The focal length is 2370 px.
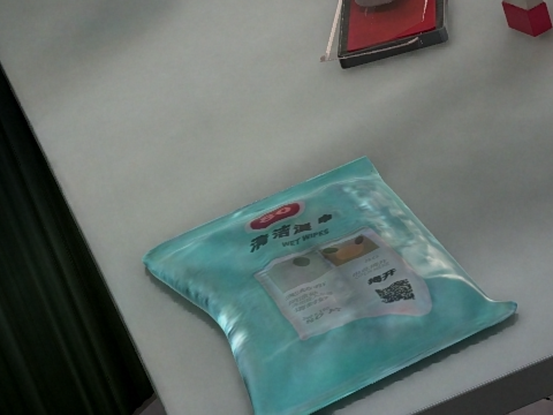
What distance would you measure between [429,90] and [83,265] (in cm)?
100.4

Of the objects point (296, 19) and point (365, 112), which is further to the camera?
point (296, 19)

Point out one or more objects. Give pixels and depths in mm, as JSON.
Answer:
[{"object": "teal wet wipes pack", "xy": [302, 339], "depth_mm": 1374}]

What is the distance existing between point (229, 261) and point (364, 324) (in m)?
0.145

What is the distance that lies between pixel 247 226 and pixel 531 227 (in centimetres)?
18.8

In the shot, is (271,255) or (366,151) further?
(366,151)

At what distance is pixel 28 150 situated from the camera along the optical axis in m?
2.546

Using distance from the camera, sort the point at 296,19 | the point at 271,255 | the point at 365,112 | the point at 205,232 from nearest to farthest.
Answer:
the point at 271,255
the point at 205,232
the point at 365,112
the point at 296,19

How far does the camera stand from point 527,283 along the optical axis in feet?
4.589

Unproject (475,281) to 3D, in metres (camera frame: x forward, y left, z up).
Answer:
(1.419, -0.119, -0.044)

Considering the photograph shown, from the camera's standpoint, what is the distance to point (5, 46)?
6.643ft

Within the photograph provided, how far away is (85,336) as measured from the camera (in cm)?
262.7

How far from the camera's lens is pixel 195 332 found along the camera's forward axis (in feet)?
4.833

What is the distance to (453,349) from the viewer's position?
4.457ft

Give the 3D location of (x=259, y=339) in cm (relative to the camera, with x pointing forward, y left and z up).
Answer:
(139.2, 1.0, -7.8)

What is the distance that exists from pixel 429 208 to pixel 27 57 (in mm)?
572

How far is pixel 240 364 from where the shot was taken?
138.7 cm

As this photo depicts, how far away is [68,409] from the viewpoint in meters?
2.615
